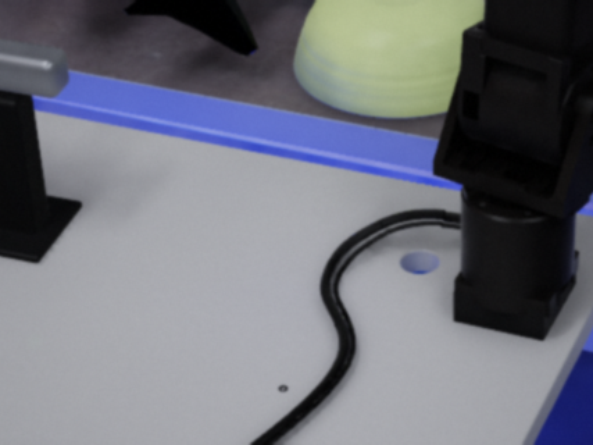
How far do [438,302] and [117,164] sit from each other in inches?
9.41

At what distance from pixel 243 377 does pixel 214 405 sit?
0.087 ft

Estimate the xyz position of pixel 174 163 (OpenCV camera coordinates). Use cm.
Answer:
(-7.3, -3.5, 142.0)

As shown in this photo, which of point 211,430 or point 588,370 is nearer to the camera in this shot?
point 211,430

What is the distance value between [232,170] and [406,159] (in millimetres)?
112

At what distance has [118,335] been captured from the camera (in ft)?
4.21

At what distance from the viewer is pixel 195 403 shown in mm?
1234

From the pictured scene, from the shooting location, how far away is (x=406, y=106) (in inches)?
56.91

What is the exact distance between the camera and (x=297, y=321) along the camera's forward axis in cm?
128.6

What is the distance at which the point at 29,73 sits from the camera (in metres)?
1.30

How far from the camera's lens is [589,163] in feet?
4.01

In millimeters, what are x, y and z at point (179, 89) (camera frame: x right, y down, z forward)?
(-74, -84, 1490)

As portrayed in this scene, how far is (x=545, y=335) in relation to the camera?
49.64 inches

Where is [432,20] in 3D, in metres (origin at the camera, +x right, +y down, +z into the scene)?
(0.083, -0.124, 1.447)

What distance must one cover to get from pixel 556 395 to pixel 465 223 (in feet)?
0.34

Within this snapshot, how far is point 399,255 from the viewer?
52.40 inches

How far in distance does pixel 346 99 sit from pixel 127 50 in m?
0.17

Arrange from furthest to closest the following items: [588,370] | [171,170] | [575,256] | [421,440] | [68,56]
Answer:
[588,370]
[68,56]
[171,170]
[575,256]
[421,440]

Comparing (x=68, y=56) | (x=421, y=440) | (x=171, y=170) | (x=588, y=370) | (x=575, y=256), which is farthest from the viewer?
(x=588, y=370)

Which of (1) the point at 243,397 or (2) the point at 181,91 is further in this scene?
(2) the point at 181,91

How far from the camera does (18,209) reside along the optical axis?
1.35 metres

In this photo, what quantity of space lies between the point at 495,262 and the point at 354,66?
0.24 m

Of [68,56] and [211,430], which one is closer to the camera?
[211,430]
